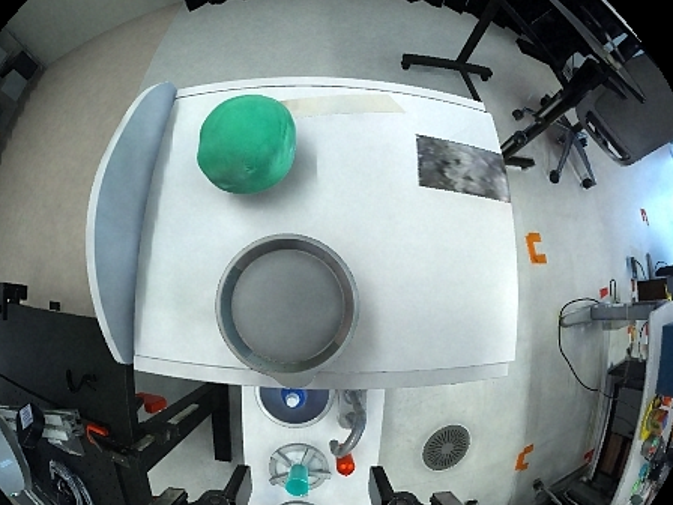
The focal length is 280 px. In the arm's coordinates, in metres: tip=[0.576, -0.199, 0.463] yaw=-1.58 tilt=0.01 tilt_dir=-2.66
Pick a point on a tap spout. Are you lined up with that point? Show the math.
Tap spout: at (347, 450)
Spot straight below the gripper: (313, 358)
Error right in the image ≈ 0.053 m
Error up in the image ≈ -0.121 m
Image right, in the arm's axes = (cos(yaw), sin(yaw)) = (cos(-1.58), sin(-1.58)) = (-0.009, -1.000)
Image up, in the arm's axes = (-sin(yaw), cos(yaw)) = (1.000, -0.009)
Move = error right × image right + error up × image up = 0.053 × (-0.009, -1.000) + (-0.121) × (1.000, -0.009) = (-0.121, -0.052) m
New position = tip + move = (0.576, -0.199) + (-0.121, -0.052) = (0.455, -0.251) m
Distance to move = √((-0.121)² + (-0.052)²) = 0.132 m
Lined up (within 0.02 m)? 0.132 ≥ 0.02, so no
